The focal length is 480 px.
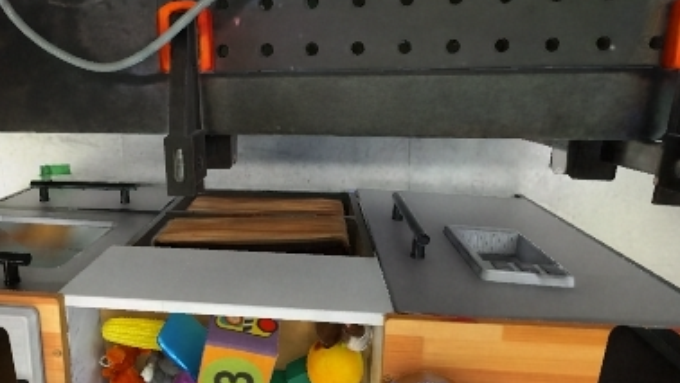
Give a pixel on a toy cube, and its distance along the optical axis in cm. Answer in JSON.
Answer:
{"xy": [231, 344], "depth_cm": 48.4}

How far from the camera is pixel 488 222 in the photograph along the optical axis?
2.706ft

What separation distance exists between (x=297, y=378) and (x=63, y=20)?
454 mm

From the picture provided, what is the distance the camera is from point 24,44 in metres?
0.269

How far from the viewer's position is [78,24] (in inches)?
10.58

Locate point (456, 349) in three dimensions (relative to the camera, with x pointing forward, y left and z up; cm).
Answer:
(48.3, -10.0, -14.6)

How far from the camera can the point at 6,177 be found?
981 mm

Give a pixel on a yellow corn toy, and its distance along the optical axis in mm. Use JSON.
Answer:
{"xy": [134, 329], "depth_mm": 531}

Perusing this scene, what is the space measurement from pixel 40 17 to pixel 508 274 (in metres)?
0.527

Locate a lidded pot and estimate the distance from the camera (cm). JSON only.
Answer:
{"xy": [436, 376], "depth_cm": 47.4}

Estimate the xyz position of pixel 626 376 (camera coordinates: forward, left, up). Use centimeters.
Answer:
(7.4, -3.7, -2.5)

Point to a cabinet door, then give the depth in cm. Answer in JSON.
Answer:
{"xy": [439, 276], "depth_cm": 58.6}

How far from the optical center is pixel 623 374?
0.075 metres

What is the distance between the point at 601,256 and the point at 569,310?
0.694 ft

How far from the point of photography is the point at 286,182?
102.1 centimetres

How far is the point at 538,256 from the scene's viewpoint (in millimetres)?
675

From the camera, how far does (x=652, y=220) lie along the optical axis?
1082 millimetres
